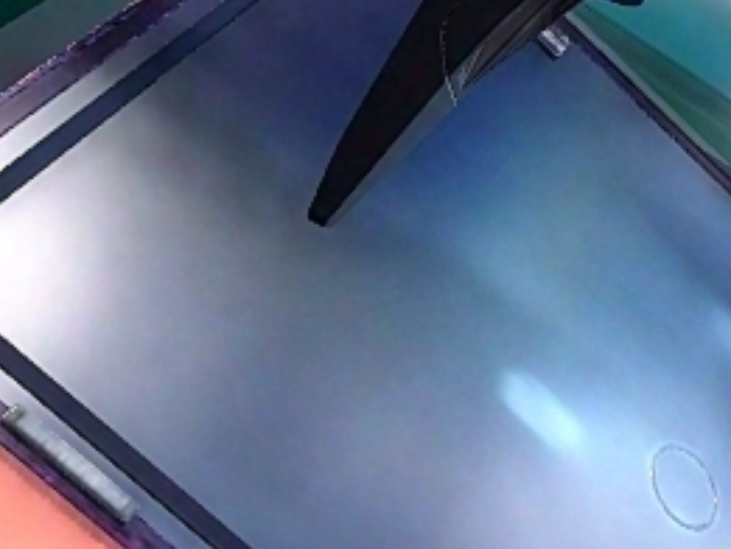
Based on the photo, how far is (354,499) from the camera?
18.4 centimetres

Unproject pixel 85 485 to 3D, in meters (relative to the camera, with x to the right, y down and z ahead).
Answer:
(-0.050, 0.037, 0.153)

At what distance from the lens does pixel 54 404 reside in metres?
0.16

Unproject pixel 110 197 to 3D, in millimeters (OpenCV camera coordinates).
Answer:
(-54, -16, 189)

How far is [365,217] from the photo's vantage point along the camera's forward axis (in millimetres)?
224

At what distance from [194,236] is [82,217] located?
2.4cm

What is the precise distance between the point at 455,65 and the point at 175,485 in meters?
0.09

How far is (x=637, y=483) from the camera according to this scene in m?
0.23

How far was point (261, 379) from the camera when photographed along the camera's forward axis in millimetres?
187

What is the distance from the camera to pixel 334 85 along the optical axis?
241 millimetres

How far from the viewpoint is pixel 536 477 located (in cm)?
21.3

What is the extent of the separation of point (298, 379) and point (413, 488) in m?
0.03

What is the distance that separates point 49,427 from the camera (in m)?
0.16

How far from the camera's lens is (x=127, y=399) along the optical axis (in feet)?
0.56

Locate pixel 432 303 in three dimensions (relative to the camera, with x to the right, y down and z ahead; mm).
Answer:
(16, 8, 222)

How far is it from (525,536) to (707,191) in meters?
0.15
